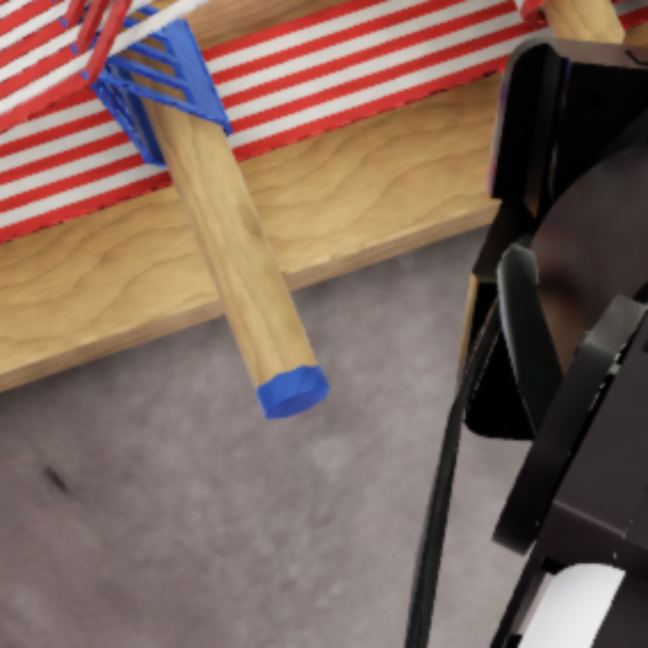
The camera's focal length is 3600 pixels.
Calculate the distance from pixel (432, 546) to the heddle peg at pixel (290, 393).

approx. 10.3 cm

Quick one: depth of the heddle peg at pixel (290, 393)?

approx. 74.2 cm

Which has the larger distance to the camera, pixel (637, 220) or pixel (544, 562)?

pixel (637, 220)

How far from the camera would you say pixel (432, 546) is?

approx. 64.6 cm

